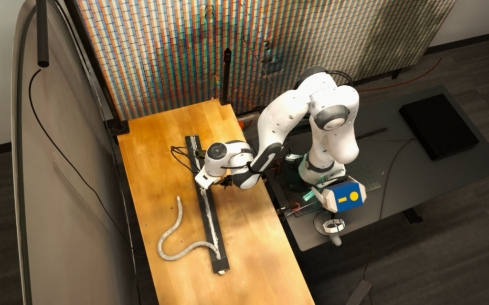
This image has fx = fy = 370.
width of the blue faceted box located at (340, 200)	0.20m
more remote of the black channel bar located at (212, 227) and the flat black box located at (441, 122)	the flat black box
